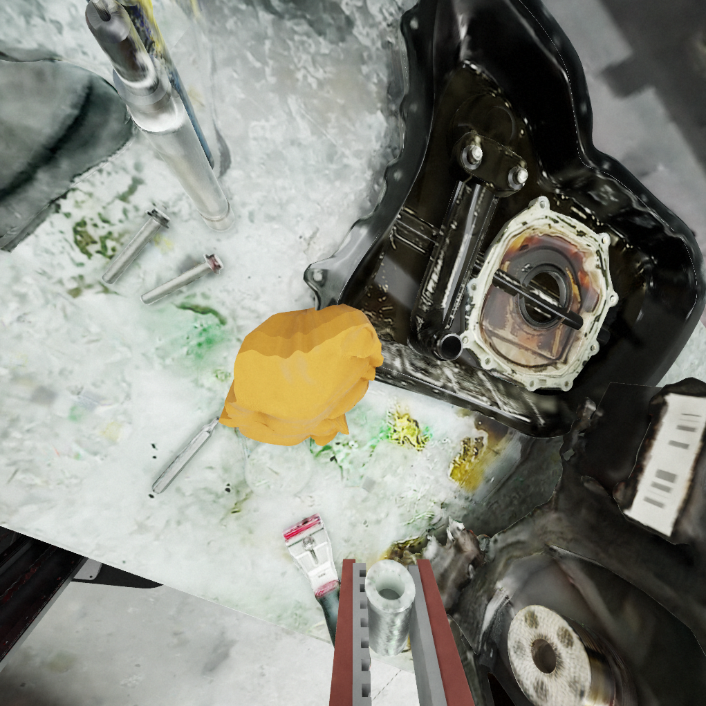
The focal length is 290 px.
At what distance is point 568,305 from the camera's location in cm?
30.9

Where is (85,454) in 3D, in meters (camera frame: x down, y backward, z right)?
(0.081, -0.231, -0.213)

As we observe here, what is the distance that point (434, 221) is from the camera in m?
0.266

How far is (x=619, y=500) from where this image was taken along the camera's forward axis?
0.207 m

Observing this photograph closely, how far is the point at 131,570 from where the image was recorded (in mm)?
251

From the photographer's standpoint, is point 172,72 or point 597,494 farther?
point 597,494

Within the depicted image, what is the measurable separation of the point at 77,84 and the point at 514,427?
0.413 meters

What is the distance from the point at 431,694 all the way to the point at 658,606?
0.798 feet

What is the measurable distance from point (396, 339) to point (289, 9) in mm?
274

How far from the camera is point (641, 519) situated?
195mm

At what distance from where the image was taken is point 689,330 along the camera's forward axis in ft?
1.039

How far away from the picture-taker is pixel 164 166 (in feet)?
0.715

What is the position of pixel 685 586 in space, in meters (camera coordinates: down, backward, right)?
(0.138, -0.169, 0.197)

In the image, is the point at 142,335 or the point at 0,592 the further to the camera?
the point at 0,592

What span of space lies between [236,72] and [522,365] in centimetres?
36.4

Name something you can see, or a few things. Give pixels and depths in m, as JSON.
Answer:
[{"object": "black engine component", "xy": [460, 235], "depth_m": 0.242}, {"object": "long bolt", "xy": [148, 299], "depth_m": 0.220}, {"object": "stained flanged cover", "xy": [552, 243], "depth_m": 0.296}, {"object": "orange rag", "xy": [314, 393], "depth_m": 0.167}, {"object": "small silver socket", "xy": [395, 610], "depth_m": 0.076}]

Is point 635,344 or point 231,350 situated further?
point 635,344

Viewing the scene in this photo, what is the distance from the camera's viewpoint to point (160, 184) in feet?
0.718
